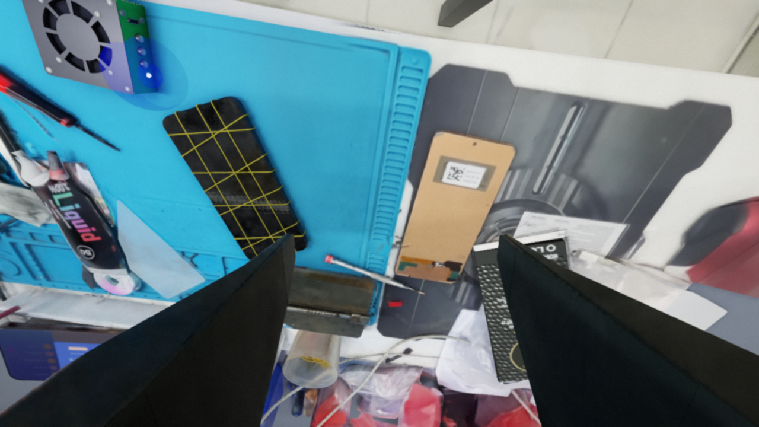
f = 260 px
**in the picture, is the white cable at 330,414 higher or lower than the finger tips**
lower

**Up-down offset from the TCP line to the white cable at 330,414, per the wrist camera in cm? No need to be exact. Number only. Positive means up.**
-33

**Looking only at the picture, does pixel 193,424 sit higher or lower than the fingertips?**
lower

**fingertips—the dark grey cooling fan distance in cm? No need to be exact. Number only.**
25

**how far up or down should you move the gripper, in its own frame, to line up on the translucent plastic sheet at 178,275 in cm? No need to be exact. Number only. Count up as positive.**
-12

